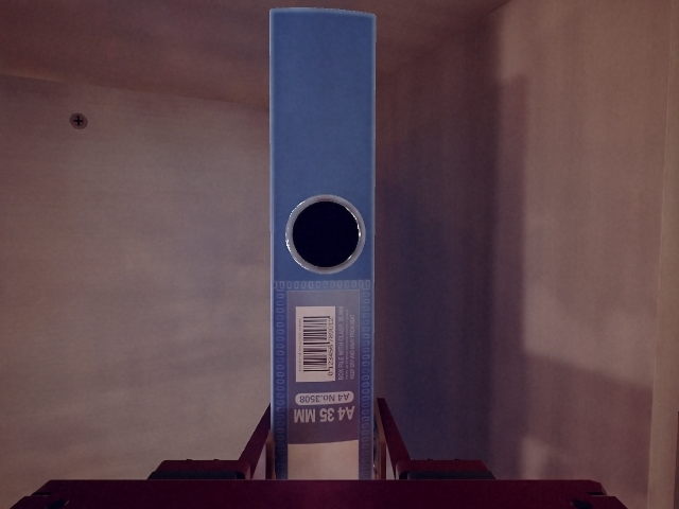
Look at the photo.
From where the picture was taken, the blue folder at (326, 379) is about sixteen centimetres away.
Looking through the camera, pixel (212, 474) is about twelve centimetres away.
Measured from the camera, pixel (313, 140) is sixteen centimetres away.
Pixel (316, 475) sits sixteen centimetres from the camera.
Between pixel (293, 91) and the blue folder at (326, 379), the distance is ten centimetres.
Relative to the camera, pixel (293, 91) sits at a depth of sixteen centimetres.
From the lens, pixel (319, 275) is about sixteen centimetres away.
